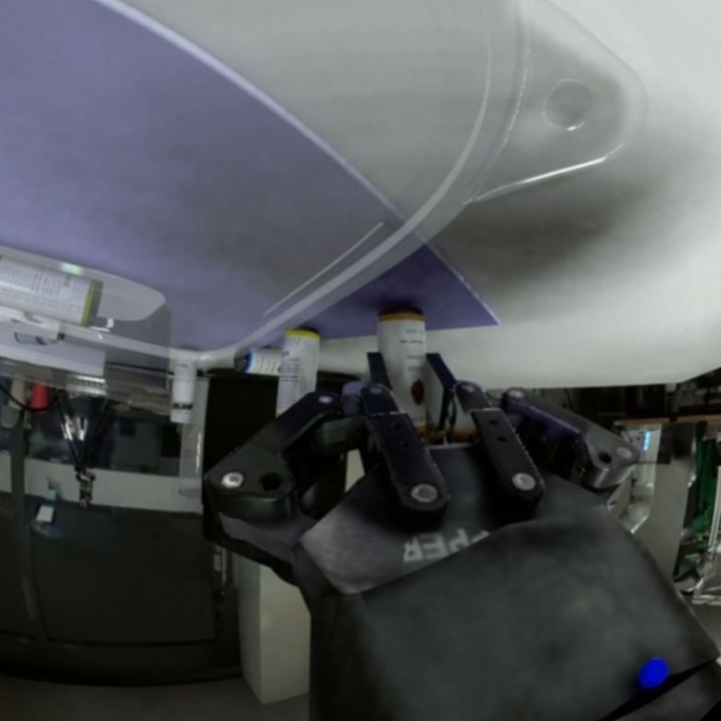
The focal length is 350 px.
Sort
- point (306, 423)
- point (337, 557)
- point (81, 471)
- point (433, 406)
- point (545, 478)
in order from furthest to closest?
point (81, 471), point (433, 406), point (306, 423), point (545, 478), point (337, 557)

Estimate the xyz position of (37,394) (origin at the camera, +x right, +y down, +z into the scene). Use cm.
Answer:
(-132.6, 15.6, 102.4)

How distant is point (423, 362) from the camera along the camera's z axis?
0.546ft

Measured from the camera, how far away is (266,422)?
482mm

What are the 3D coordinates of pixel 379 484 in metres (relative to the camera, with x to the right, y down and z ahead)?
(0.005, 0.032, 0.088)

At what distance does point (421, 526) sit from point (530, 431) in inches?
2.98

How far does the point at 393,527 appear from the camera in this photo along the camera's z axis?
0.241 feet

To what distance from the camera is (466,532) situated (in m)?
0.071

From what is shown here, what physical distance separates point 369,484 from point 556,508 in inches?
1.94

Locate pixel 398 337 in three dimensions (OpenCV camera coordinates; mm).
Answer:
(18, -10, 161)

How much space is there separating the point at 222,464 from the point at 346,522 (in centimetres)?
3.6

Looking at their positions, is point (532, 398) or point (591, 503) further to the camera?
point (532, 398)

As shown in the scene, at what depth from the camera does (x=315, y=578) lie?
0.204 feet

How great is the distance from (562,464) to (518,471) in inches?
2.02

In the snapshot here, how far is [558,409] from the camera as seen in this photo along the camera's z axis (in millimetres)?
115

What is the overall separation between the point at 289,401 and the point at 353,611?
0.173 metres

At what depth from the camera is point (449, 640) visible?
34mm

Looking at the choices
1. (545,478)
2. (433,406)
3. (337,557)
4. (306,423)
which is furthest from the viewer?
(433,406)

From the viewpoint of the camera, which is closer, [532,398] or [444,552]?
[444,552]

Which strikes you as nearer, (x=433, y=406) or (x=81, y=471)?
(x=433, y=406)

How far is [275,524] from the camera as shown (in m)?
0.080

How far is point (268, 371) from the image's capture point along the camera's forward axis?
12.20 inches

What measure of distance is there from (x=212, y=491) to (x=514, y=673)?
7.6cm
